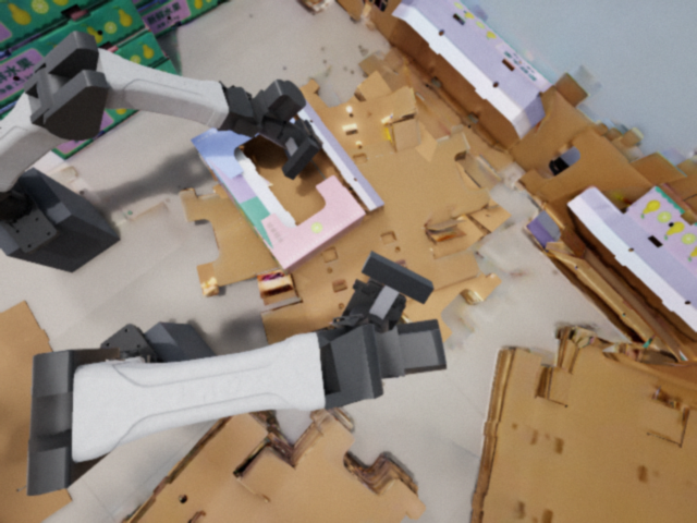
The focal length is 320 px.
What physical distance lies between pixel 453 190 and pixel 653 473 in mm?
933

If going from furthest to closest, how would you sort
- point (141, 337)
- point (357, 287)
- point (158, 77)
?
point (141, 337) > point (158, 77) > point (357, 287)

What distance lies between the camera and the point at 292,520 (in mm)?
699

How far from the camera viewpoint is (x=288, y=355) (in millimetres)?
277

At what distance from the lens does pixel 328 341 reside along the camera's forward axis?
292 mm

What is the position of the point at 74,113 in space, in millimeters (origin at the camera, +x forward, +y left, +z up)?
(456, 385, 208)

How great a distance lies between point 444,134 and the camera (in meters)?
1.059

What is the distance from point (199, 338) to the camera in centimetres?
82.4

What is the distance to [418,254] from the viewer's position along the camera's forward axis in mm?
913

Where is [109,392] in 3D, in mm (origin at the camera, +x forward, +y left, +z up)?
(234, 173, -95)

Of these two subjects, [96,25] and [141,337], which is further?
[96,25]

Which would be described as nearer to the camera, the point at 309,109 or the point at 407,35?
the point at 309,109

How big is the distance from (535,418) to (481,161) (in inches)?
30.39

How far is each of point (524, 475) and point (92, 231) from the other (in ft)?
4.018

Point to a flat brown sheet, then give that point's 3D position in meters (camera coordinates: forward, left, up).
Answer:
(366,129), at (0.974, -0.054, 0.398)

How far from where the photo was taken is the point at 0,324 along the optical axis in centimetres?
79.2

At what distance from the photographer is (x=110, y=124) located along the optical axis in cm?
91.9

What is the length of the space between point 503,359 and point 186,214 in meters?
0.943
